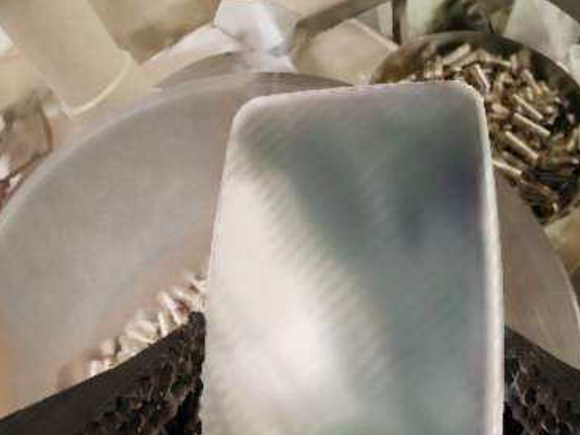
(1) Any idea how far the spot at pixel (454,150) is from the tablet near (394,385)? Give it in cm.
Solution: 5.6 centimetres.
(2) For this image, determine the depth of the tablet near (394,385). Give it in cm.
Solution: 7.4 centimetres.
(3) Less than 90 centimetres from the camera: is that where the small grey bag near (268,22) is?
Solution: Yes.
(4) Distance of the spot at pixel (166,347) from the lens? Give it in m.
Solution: 0.077 metres.
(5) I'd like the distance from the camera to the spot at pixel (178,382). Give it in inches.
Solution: 3.1 inches.
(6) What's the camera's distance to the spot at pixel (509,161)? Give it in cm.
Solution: 24.4 centimetres.
